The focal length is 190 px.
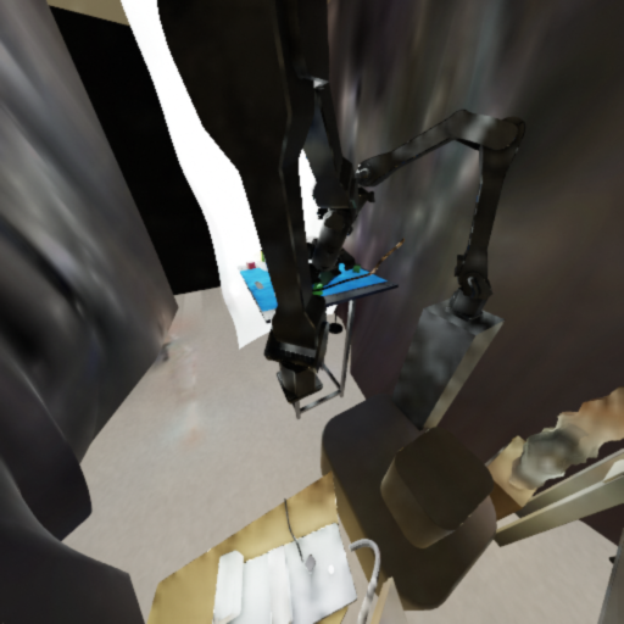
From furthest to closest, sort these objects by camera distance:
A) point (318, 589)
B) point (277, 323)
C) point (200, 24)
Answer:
point (318, 589), point (277, 323), point (200, 24)

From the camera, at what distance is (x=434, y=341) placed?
558 mm

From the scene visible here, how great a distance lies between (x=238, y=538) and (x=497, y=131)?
2.952 ft

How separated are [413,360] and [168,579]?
73.4cm

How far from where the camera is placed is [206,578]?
1.101ft

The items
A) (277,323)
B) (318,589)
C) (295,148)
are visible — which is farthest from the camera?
(318,589)

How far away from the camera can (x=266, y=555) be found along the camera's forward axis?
1.121ft

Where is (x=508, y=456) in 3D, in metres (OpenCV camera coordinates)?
(0.635, 0.466, 0.617)

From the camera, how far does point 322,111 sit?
19.2 cm

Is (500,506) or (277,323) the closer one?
(277,323)

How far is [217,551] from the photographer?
1.182 feet

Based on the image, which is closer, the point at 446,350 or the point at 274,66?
the point at 274,66

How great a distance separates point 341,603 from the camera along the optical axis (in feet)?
0.987

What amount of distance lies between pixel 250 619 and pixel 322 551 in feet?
0.424

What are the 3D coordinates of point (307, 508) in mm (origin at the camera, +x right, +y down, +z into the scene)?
(-9, 419, 408)

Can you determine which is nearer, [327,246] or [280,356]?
[280,356]

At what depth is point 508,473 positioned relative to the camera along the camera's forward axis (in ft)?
1.904

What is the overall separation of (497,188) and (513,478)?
2.519 ft

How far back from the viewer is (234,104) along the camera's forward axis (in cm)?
11.7

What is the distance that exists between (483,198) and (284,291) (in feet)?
1.573

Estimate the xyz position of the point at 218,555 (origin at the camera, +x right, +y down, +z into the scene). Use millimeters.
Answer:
(-174, 453, 357)

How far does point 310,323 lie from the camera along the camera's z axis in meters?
0.249

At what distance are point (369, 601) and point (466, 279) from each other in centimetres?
58.9
